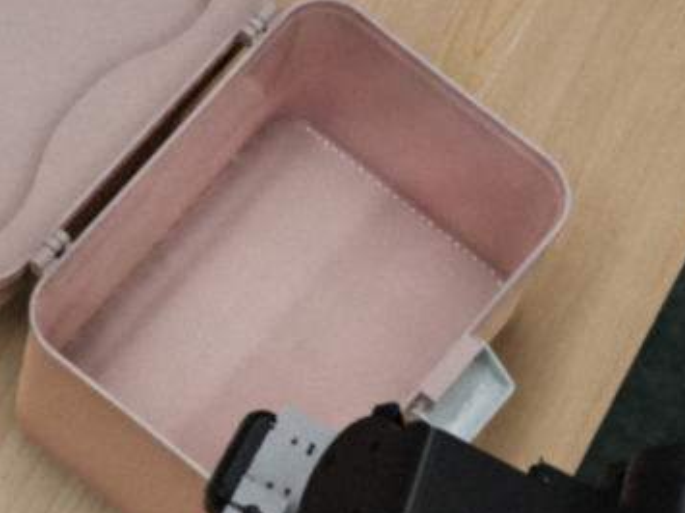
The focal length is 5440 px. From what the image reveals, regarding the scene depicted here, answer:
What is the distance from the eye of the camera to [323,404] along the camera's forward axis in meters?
2.452

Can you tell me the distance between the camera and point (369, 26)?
239.6 centimetres

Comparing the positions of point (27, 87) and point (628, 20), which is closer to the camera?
point (27, 87)

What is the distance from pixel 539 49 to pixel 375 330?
167 mm

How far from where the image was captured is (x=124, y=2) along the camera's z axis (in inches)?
95.08

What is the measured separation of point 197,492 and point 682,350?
862 millimetres

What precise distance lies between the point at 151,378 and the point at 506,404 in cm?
16.3

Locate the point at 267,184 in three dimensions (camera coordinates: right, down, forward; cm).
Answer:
(-3.4, -3.3, 248.9)

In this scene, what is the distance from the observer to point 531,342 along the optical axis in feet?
8.144

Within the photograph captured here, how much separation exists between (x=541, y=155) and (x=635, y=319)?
0.470 feet

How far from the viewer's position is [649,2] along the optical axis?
8.384 ft

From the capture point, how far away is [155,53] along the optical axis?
2.394m

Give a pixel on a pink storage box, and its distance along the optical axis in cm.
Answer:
(301,228), 248.3 cm

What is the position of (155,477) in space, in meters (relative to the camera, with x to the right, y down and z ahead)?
(-0.081, 0.096, 2.351)

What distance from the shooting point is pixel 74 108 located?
238.0 centimetres

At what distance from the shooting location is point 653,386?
3.139m
